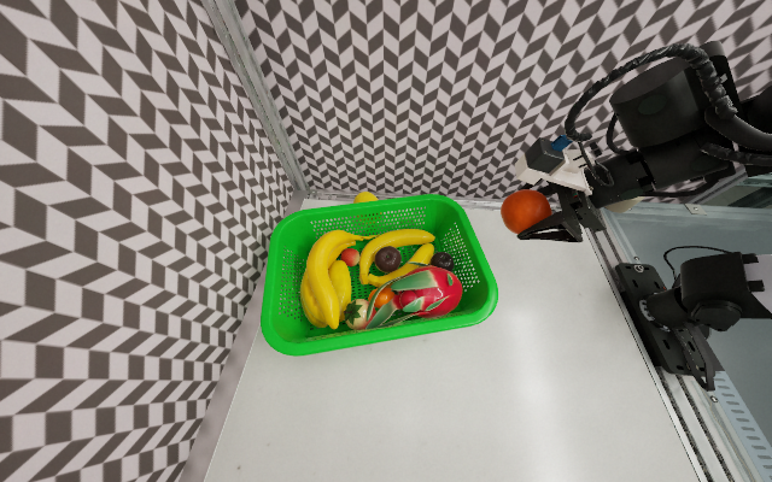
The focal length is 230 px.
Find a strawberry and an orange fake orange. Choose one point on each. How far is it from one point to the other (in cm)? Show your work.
Strawberry: at (355, 306), depth: about 38.3 cm
Orange fake orange: at (514, 212), depth: about 35.2 cm
Gap in the image plane: about 29.3 cm
Depth gap = 38.3 - 35.2 = 3.1 cm
Distance = sqrt(gap in the image plane^2 + depth gap^2) = sqrt(29.3^2 + 3.1^2) = 29.5 cm
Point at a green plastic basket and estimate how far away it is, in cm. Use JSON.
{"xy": [302, 235], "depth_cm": 47.4}
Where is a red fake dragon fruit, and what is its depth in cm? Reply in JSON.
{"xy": [428, 293], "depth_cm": 36.5}
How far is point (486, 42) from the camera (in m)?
0.359
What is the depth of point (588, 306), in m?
0.451
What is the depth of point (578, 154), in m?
0.271
